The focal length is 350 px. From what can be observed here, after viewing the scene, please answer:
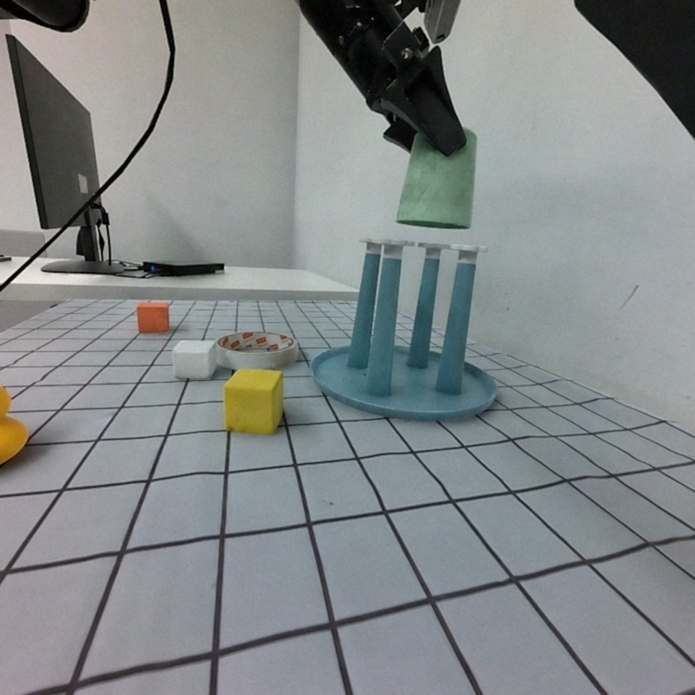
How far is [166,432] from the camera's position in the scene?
23.5cm

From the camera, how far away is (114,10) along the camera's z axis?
1.20 m

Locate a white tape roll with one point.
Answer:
(234, 361)

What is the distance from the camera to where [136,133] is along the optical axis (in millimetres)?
1309

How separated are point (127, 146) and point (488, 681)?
5.607 feet

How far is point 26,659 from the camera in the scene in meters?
0.11

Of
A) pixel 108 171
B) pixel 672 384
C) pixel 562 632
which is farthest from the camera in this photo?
pixel 108 171

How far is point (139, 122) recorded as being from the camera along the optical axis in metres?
1.30

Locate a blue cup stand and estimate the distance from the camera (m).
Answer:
(411, 376), 0.361 m

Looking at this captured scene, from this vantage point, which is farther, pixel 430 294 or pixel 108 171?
pixel 108 171

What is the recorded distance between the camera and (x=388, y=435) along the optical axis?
0.822 ft

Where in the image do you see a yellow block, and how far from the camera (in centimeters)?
(242, 391), 23.1 centimeters

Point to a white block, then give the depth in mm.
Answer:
[198,357], 315 mm

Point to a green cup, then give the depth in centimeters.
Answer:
(434, 201), 31.4 centimeters

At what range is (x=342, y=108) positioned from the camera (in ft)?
3.30

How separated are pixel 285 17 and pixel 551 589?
1.88 m

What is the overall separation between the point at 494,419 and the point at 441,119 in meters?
0.25

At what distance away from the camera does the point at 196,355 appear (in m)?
0.31

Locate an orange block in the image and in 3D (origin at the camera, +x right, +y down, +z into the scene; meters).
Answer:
(153, 315), at (-0.247, -0.041, 0.446)

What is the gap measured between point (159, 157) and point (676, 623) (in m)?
1.71

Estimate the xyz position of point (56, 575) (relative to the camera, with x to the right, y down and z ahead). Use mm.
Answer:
(-111, 87, 134)

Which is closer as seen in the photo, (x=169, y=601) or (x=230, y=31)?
(x=169, y=601)

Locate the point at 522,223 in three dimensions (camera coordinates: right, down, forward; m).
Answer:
(0.224, -0.159, 0.449)
